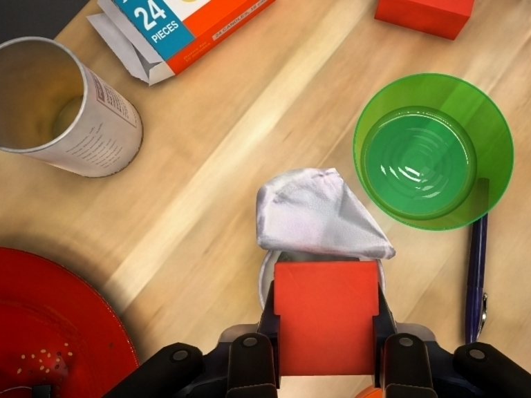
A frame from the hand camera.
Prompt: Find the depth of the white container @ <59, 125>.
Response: It's 333 mm away.

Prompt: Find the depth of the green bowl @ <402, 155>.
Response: It's 335 mm away.

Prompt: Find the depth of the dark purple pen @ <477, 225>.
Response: It's 323 mm away.

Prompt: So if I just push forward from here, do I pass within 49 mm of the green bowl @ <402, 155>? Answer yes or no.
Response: no

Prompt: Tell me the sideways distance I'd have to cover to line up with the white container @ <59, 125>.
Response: 219 mm left, roughly.

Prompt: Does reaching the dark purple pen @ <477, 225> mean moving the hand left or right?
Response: Should be right.

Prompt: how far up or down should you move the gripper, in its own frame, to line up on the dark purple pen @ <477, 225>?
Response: You'd move 25 mm down.

